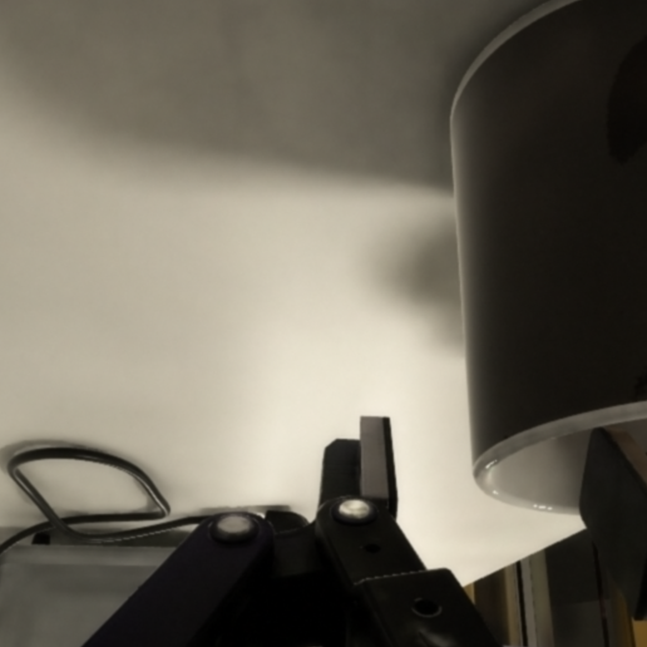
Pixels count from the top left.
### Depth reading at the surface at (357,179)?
23.6 centimetres

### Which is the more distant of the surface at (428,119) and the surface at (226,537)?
the surface at (428,119)

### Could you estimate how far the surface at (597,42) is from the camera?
16.1 centimetres

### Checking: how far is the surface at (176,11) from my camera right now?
18.0 centimetres

